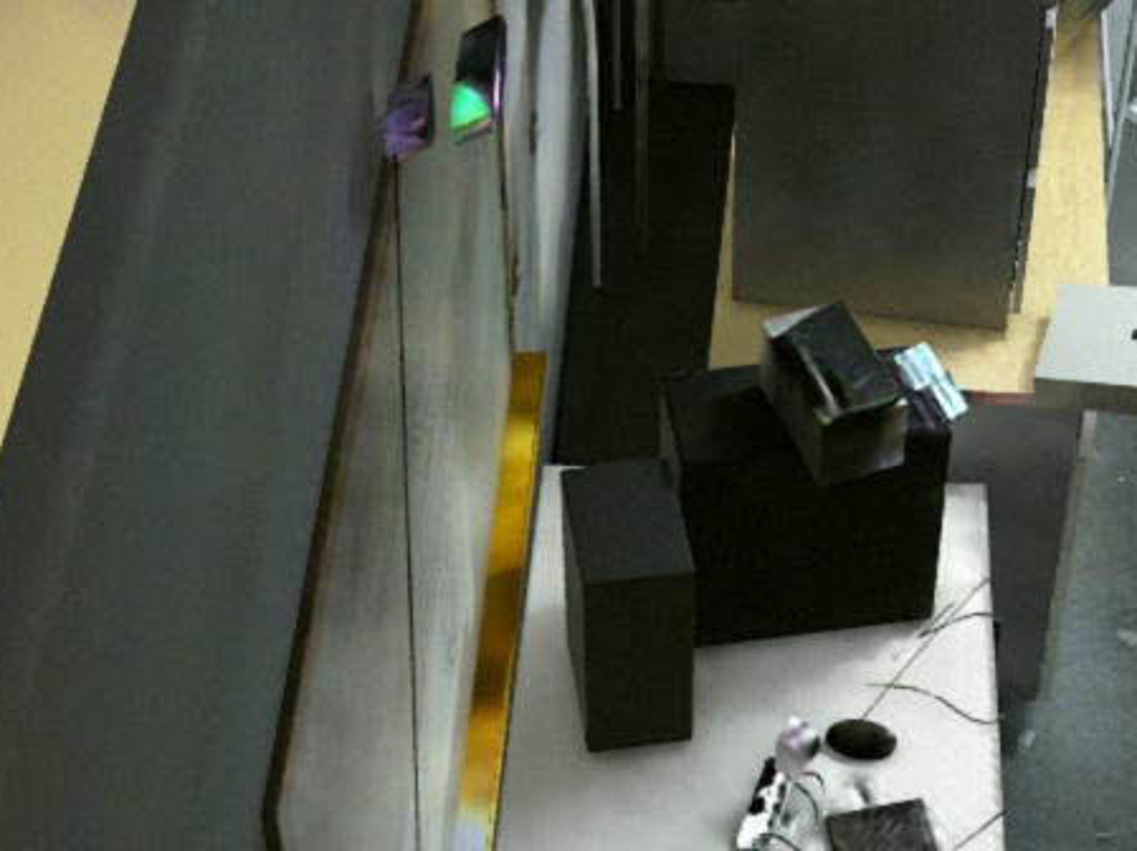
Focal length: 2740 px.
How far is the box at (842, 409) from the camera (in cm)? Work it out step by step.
Actual size ~ 26.6 cm
Opposite edges: (786, 314), (878, 470)
Size in pixels = sqrt((878 - 786)**2 + (470 - 314)**2) = 181 px
Depth = focal length * actual size / size in pixels = 2740 * 26.6 / 181 = 402.7 cm
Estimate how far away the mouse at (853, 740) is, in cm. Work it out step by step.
Actual size ~ 10.4 cm
Opposite edges: (826, 740), (896, 740)
Size in pixels = 896 - 826 = 70 px
Depth = focal length * actual size / size in pixels = 2740 * 10.4 / 70 = 407.1 cm
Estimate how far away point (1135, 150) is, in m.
6.135
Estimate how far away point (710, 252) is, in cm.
594.0
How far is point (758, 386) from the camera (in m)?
4.049
